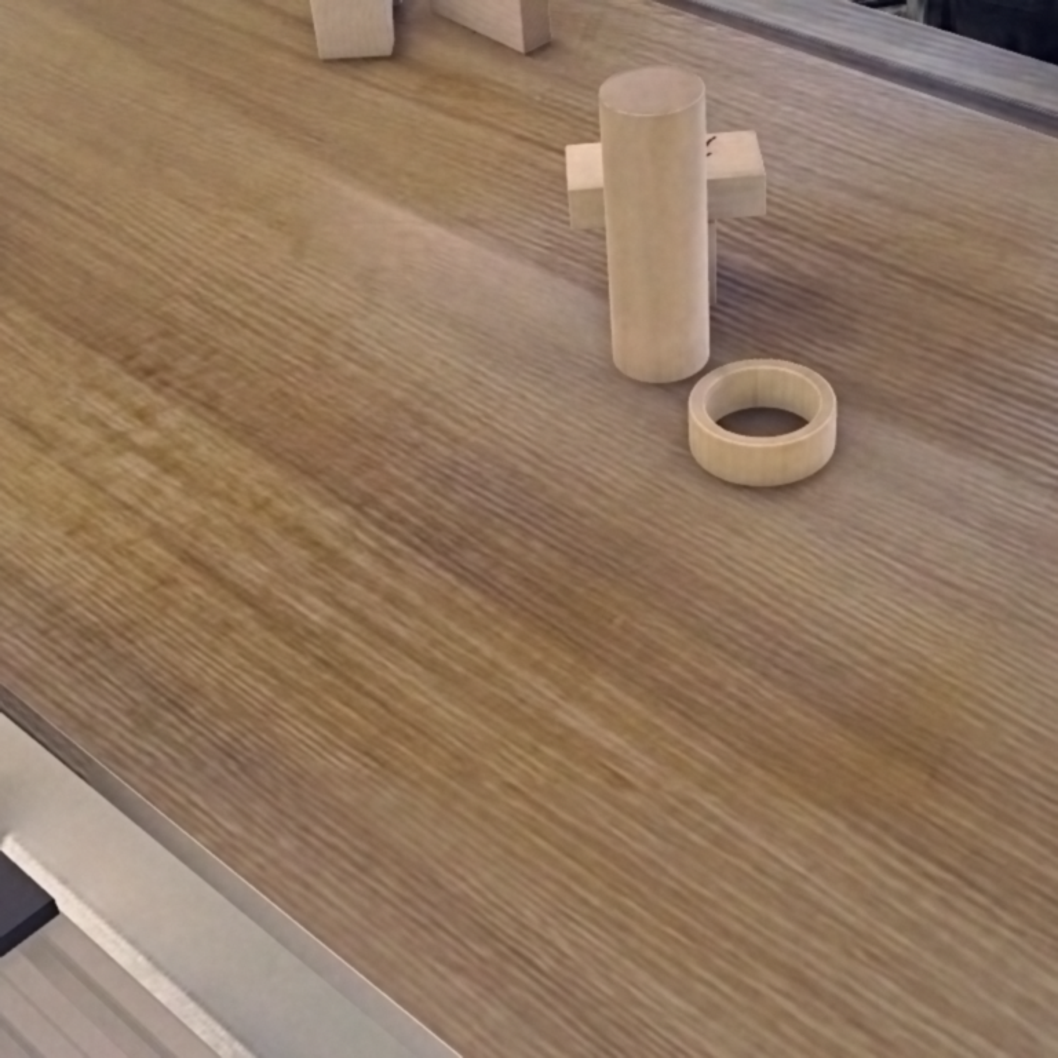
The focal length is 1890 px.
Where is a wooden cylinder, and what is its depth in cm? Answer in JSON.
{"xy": [656, 345], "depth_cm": 56.8}
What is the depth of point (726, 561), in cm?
51.4
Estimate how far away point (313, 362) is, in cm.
60.1
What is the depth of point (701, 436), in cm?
53.7
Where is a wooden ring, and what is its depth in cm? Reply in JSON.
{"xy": [796, 456], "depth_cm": 53.0}
